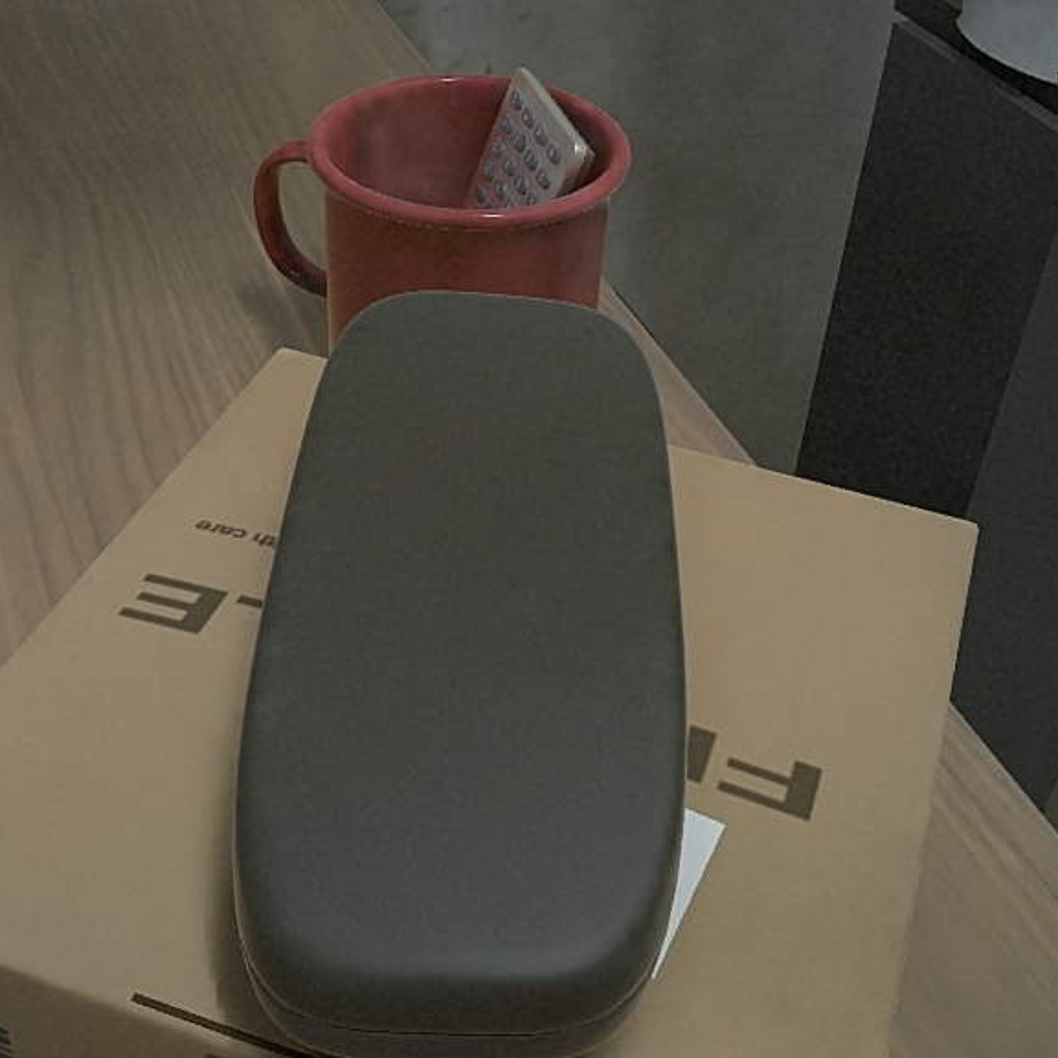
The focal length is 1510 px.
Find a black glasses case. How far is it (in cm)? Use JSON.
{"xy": [493, 893], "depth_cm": 18.4}
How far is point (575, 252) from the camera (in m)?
0.42
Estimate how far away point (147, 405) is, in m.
0.46
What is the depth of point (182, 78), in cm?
64.5
